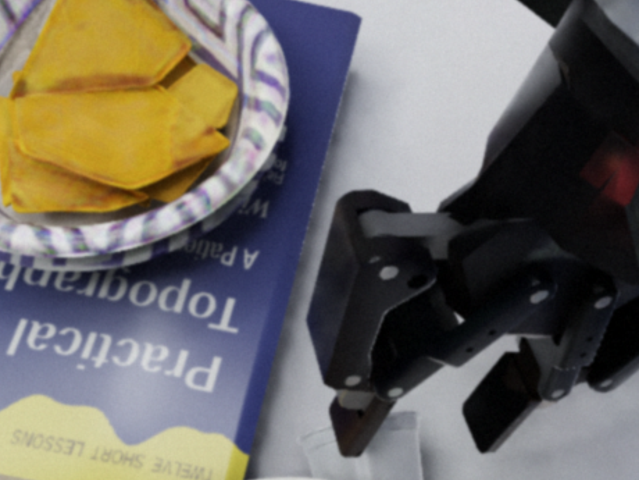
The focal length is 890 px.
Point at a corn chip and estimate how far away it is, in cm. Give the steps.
Pixel: (127, 153)
Edges: (21, 148), (216, 129)
Apparent size = √((216 - 21)² + (148 - 129)²) = 196 px
Real size ≈ 7.4 cm
Distance = focal length · real size / apparent size = 890 · 7.4 / 196 = 33.6 cm
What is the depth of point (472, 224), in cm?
24.3
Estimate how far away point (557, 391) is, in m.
0.313
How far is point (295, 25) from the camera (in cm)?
42.4
